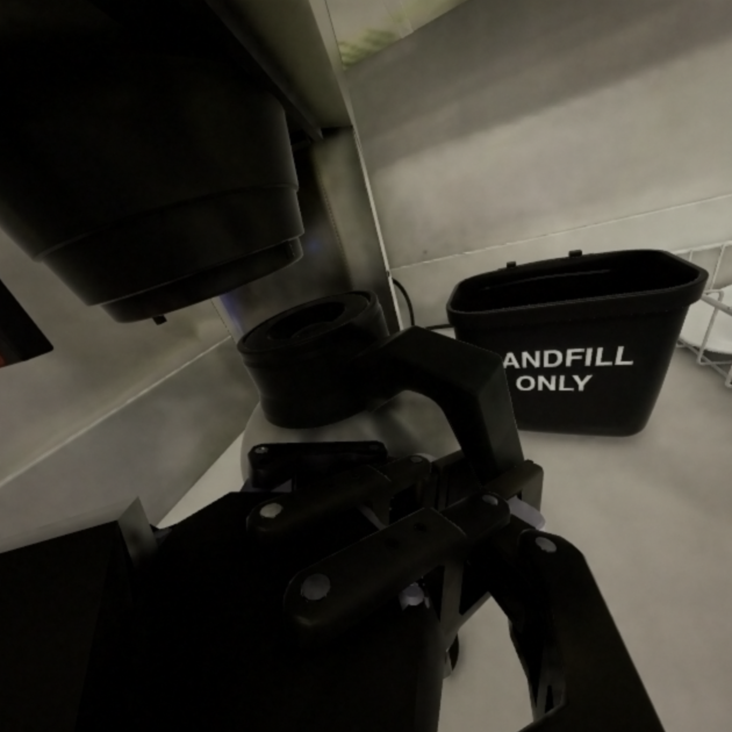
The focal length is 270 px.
the white dish rack at (730, 311) depth (from camera) (centimetres) ... 25
front-most of the black landfill bin at (562, 322), point (540, 57) ... black landfill bin at (562, 322)
closer to viewer point (159, 286) vs the black coffee equipment at (108, 144) ... black coffee equipment at (108, 144)
dist the black coffee equipment at (108, 144) to the white dish rack at (730, 311) (centimetres) ... 46
the black landfill bin at (562, 322) to point (159, 286) dist (centimetres) ... 28
d(point (540, 57), point (684, 615)) (centimetres) ... 62
nearest to cam (point (272, 447)|point (684, 615)) ... point (272, 447)
point (442, 300) to point (18, 59) straight line (centimetres) ... 58
